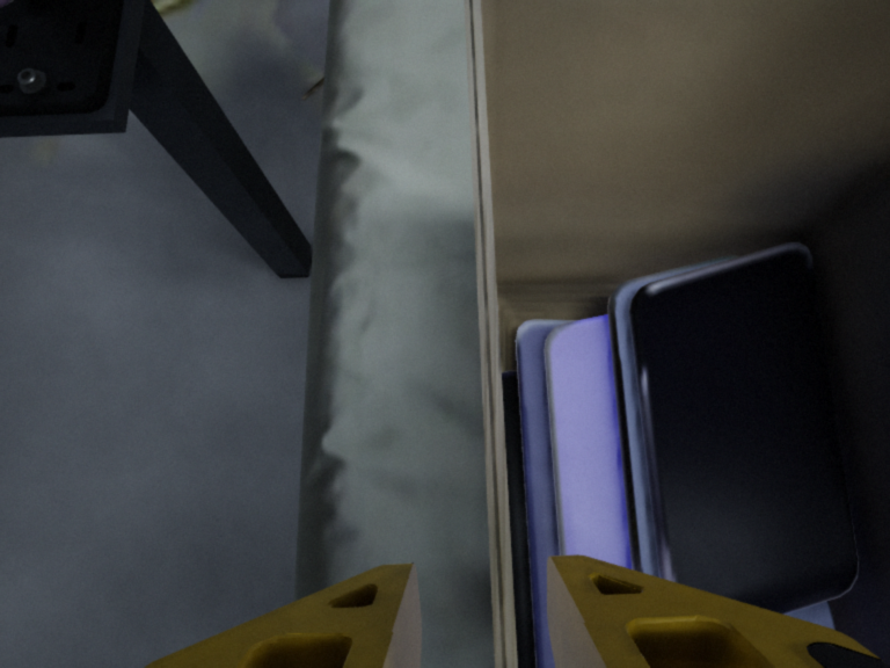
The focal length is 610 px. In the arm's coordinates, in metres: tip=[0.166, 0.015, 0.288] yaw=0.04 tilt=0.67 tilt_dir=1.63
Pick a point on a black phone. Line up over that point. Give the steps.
Black phone: at (764, 435)
Where the gripper would land: (479, 531)
Gap right in the picture ~ 0.111 m
Gap up in the picture ~ 0.032 m
Picture right, in the arm's axes = (cos(yaw), sin(yaw)) = (cos(0.04), sin(0.04)) = (0.999, 0.040)
Picture up, in the arm's axes = (-sin(yaw), cos(yaw)) = (-0.040, 0.999)
Move = gap right * picture right + gap up * picture up = 0.111 * (0.999, 0.040) + 0.032 * (-0.040, 0.999) = (0.110, 0.036) m
Goal = tip + move = (0.166, 0.015) + (0.110, 0.036) = (0.276, 0.051) m
Distance to move = sqrt(0.110**2 + 0.036**2) = 0.116 m
Already lined up (within 0.02 m)? 0.116 >= 0.02, so no
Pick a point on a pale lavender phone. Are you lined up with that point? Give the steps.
Pale lavender phone: at (603, 489)
Where the gripper would land: (479, 531)
Gap right in the picture ~ 0.052 m
Gap up in the picture ~ 0.015 m
Picture right, in the arm's axes = (cos(yaw), sin(yaw)) = (cos(0.04), sin(0.04)) = (0.999, 0.040)
Picture up, in the arm's axes = (-sin(yaw), cos(yaw)) = (-0.040, 0.999)
Move = gap right * picture right + gap up * picture up = 0.052 * (0.999, 0.040) + 0.015 * (-0.040, 0.999) = (0.051, 0.017) m
Goal = tip + move = (0.166, 0.015) + (0.051, 0.017) = (0.217, 0.032) m
Distance to move = sqrt(0.051**2 + 0.017**2) = 0.054 m
Lined up (within 0.02 m)? 0.054 >= 0.02, so no
